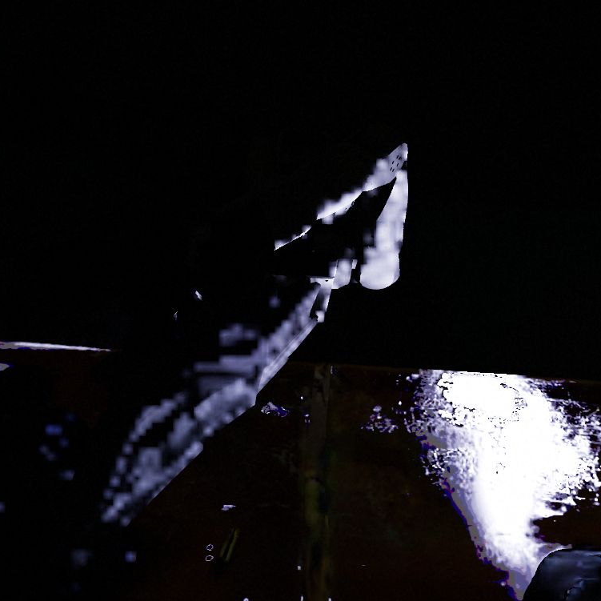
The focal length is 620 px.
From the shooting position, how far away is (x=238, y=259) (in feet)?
2.708

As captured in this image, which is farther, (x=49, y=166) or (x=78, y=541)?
(x=49, y=166)

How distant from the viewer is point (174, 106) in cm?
227.9

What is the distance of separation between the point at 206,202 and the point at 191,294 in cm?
64.0

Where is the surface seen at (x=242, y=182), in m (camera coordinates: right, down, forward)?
(-0.200, -0.408, 2.148)

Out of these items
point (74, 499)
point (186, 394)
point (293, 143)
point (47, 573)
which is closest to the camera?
point (74, 499)

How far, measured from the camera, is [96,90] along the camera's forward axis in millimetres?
2289

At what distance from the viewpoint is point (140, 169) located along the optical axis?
83.29 inches

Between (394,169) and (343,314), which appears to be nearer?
(394,169)

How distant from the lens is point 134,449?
90.6 cm

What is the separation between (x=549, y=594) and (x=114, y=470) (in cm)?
100.0

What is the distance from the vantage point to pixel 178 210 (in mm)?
2064

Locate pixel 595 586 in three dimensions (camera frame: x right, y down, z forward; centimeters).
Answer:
(62.7, 60.6, 131.4)

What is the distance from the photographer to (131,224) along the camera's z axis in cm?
216.0

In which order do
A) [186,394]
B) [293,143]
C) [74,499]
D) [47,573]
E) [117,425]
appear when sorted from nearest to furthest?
[117,425]
[74,499]
[186,394]
[47,573]
[293,143]

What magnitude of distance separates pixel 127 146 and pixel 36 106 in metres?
0.385

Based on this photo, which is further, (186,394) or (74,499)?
(186,394)

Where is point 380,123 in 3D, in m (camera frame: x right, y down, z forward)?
(0.160, -0.352, 1.233)

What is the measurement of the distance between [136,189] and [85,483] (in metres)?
1.447

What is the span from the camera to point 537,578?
4.531 ft

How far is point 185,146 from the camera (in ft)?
7.051

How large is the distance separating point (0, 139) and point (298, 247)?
52.38 inches

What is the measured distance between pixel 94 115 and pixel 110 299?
26.20 inches
